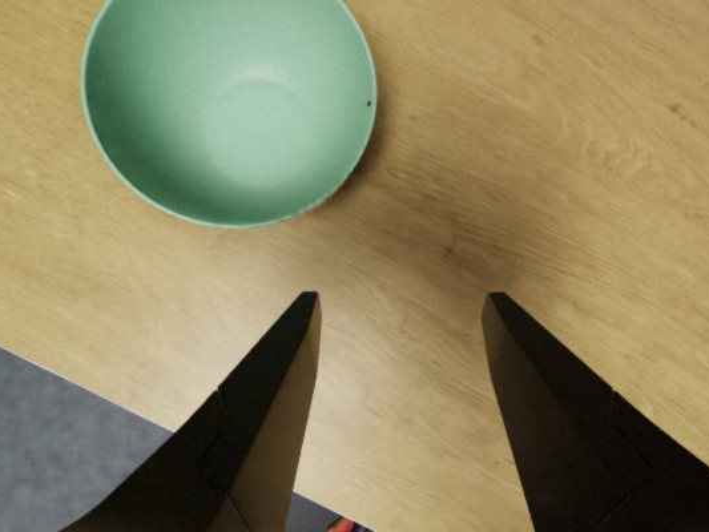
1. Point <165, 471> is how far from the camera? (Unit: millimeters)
around 52 mm
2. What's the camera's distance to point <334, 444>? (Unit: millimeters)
around 261 mm
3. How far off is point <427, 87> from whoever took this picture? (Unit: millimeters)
around 270 mm
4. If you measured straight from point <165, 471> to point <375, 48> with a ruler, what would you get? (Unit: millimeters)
around 288 mm
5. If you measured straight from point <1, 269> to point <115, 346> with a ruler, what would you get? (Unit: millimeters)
around 86 mm
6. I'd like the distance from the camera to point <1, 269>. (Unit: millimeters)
around 254 mm
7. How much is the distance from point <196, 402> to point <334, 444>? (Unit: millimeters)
around 99 mm
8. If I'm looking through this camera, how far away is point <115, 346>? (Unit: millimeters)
around 256 mm
